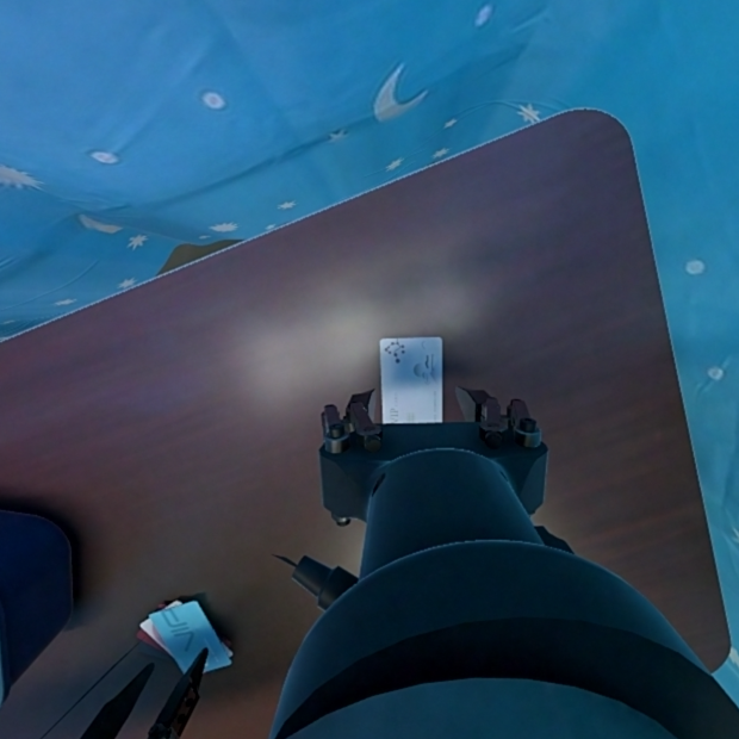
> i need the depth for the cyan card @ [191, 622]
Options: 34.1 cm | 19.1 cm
34.1 cm
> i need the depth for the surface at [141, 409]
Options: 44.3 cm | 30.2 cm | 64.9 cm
30.2 cm
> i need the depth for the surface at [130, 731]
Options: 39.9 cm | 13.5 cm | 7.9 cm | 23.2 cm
39.9 cm
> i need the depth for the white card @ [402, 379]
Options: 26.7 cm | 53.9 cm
26.7 cm
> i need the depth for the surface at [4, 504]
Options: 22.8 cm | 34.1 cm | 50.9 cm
34.1 cm
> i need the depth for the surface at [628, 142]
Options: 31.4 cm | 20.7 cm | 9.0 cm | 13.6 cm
20.7 cm
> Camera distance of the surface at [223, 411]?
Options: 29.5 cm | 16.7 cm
29.5 cm
